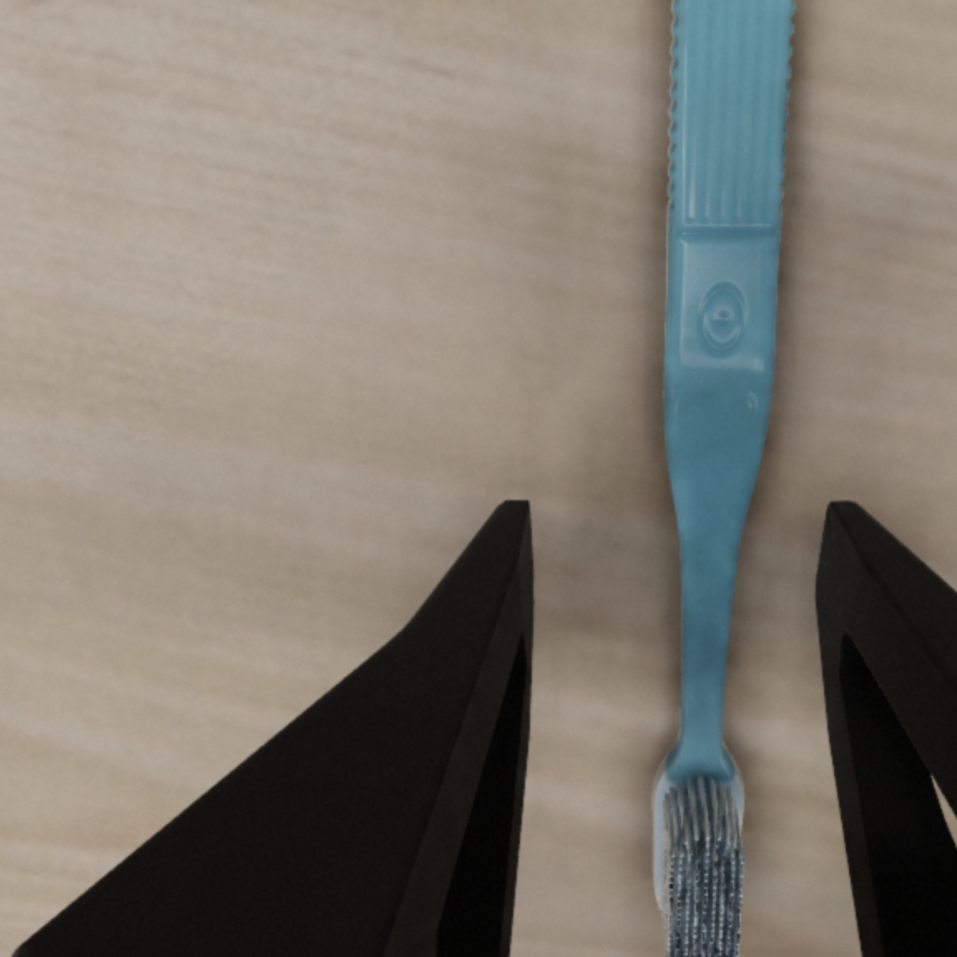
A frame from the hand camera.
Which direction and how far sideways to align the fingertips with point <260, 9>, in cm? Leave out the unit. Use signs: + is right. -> -4.4
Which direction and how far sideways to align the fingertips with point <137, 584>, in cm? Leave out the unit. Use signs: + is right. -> -6.9
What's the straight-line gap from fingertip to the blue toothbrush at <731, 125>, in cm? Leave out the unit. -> 4.5
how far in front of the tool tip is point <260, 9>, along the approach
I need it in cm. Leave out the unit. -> 2.7
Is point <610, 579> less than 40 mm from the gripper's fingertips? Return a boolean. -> True
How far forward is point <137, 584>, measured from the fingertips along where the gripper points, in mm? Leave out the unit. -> 11
